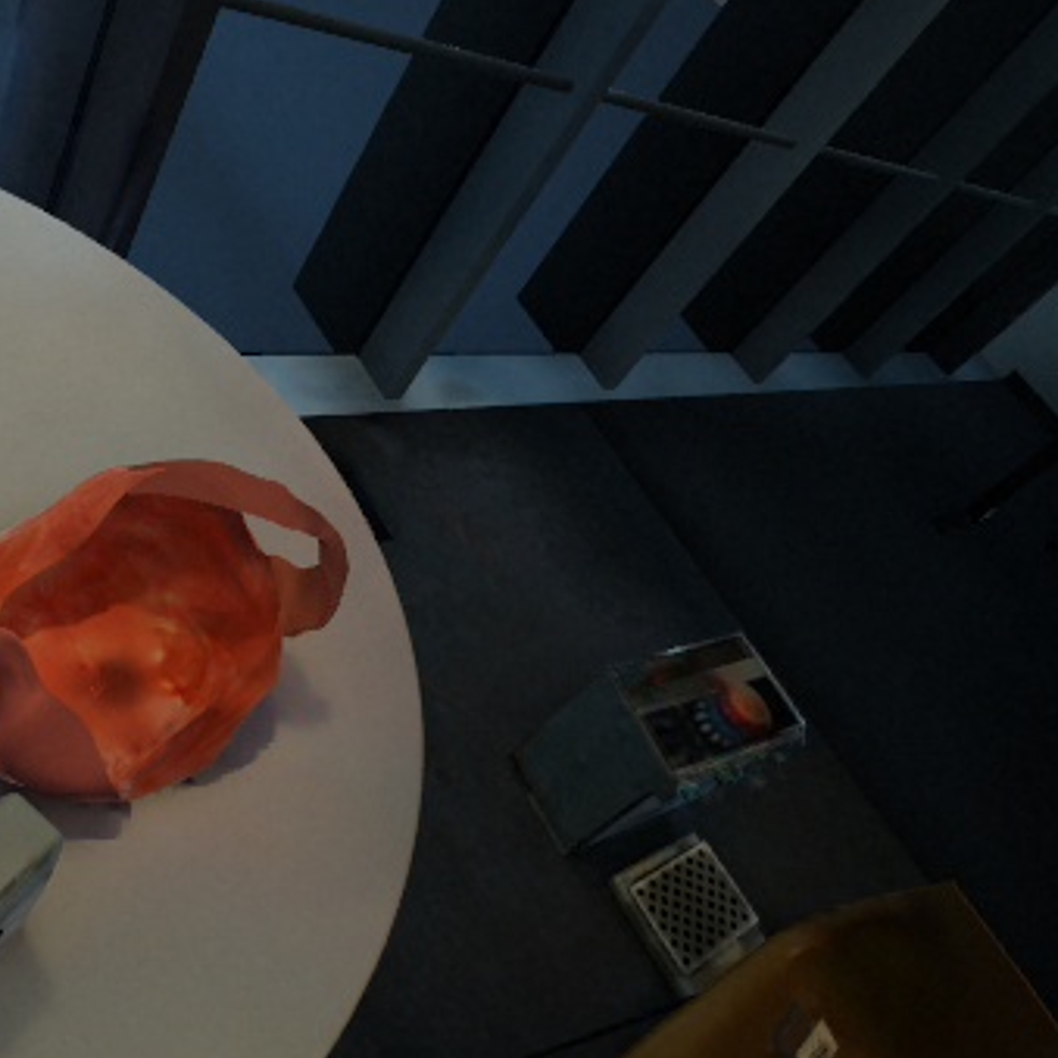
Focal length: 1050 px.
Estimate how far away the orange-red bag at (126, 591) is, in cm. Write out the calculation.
Real size ~ 18.5 cm
Edges: (67, 493), (221, 749)
Size in pixels = sqrt((221 - 67)**2 + (749 - 493)**2) = 299 px
Distance = focal length * real size / size in pixels = 1050 * 18.5 / 299 = 65.0 cm
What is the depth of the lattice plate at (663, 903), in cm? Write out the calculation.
Real size ~ 20.7 cm
Edges: (666, 864), (722, 948)
Size in pixels = sqrt((722 - 666)**2 + (948 - 864)**2) = 101 px
Distance = focal length * real size / size in pixels = 1050 * 20.7 / 101 = 215.2 cm
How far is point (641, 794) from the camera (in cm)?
208.4
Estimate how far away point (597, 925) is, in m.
2.190
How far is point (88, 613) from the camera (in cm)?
69.1
